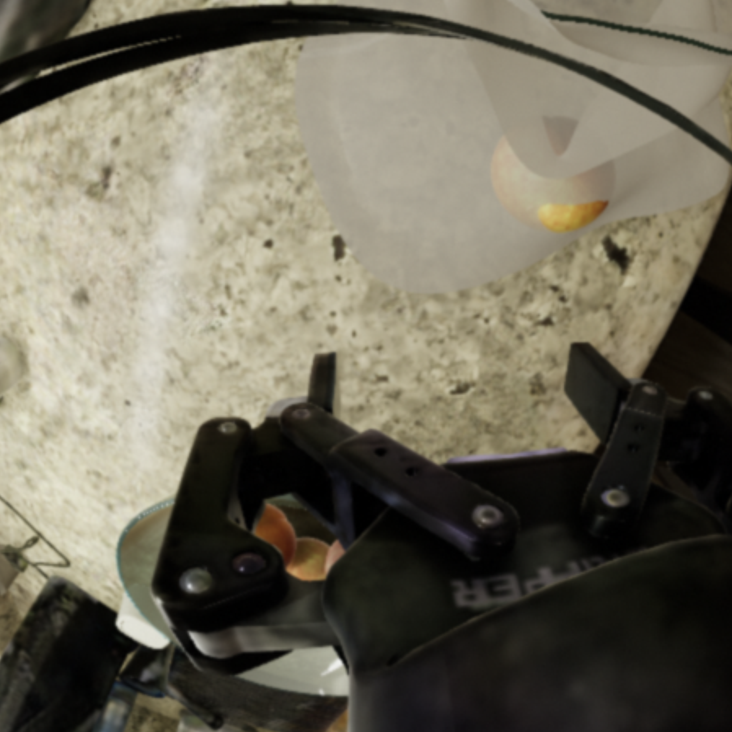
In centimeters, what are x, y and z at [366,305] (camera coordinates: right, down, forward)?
(0.0, -4.0, 29.9)

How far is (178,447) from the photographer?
0.365 metres

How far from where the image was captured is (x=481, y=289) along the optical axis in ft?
0.951

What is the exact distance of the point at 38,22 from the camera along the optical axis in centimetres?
18.1

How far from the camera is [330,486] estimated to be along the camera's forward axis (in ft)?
0.401

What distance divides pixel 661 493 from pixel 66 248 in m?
0.380

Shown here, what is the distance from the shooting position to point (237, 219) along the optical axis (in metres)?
0.277

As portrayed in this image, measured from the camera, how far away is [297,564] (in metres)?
0.347

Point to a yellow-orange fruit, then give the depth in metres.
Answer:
(563, 220), 0.213 metres

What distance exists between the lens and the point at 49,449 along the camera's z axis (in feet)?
1.260

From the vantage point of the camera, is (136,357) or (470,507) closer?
(470,507)

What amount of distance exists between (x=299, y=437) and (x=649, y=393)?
9.8cm

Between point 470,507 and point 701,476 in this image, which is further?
point 701,476

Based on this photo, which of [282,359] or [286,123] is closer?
[286,123]

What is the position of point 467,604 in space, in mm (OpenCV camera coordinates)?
(16, 38, 65)

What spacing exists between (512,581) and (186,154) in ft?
0.963

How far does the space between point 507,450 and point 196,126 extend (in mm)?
329

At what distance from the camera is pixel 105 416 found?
1.171 ft
